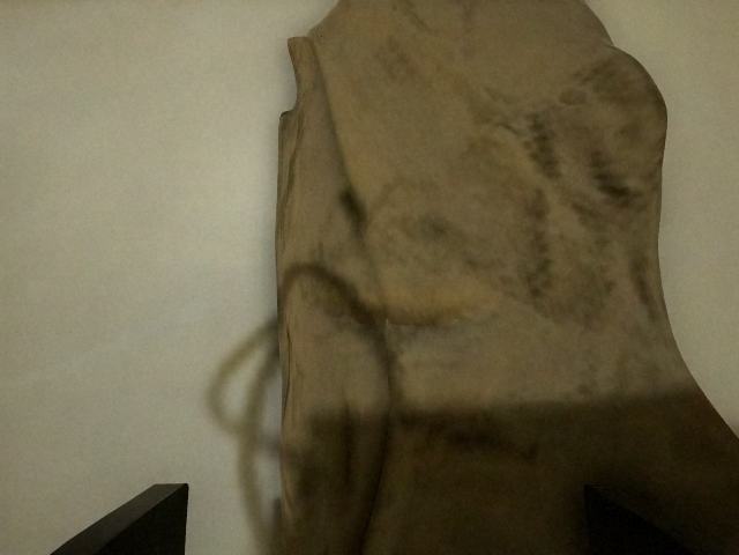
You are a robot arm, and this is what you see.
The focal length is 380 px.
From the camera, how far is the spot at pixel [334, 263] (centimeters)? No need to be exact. 12 centimeters
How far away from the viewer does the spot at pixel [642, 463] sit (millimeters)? 90 millimeters
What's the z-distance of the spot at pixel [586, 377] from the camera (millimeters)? 100 millimeters
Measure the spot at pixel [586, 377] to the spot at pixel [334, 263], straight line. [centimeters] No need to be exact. 8 centimeters
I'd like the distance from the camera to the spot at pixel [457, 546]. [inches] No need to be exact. 4 inches
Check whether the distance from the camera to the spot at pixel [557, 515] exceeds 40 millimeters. yep
